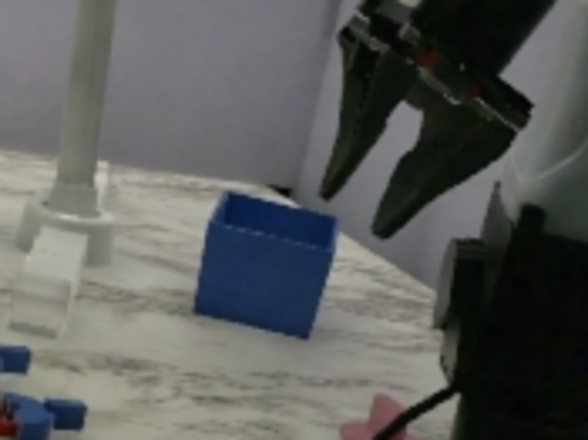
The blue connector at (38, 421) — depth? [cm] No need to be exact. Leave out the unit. 89
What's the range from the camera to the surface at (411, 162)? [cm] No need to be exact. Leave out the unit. 103
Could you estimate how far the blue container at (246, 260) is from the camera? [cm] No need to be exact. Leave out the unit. 118
